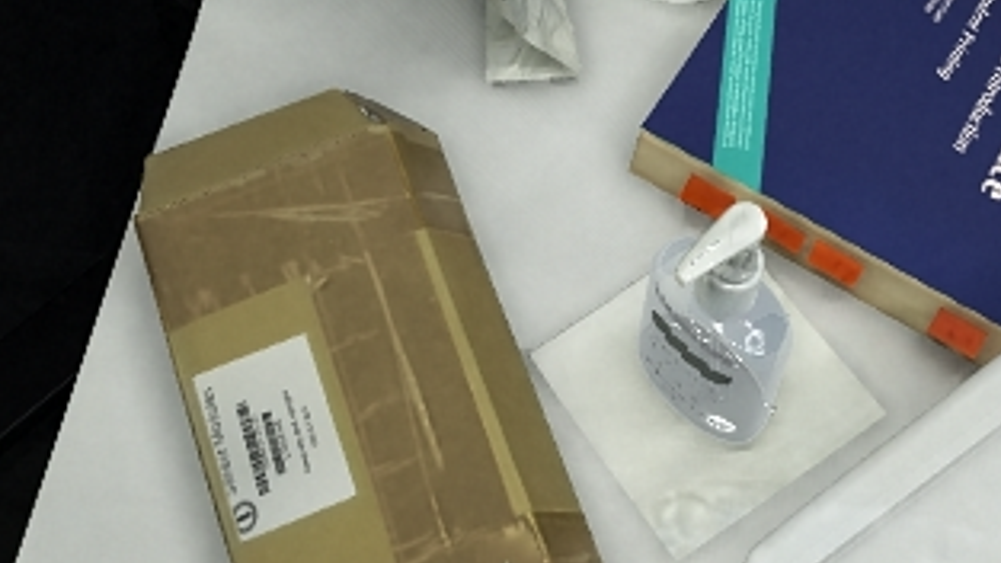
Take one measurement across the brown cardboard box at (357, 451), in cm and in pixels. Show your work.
Physical size: about 14.2 cm
Edges: (214, 504), (533, 388)
Apparent size = sqrt((533 - 214)^2 + (504 - 388)^2) = 339 px
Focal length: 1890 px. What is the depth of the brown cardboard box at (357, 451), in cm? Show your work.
Distance = focal length * physical size / apparent size = 1890 * 14.2 / 339 = 79.2 cm
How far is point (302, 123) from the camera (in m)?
0.88
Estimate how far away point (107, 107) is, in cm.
172.0
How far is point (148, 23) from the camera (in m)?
1.77
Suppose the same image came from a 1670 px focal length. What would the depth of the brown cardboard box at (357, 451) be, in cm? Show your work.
Distance = focal length * physical size / apparent size = 1670 * 14.2 / 339 = 70.0 cm
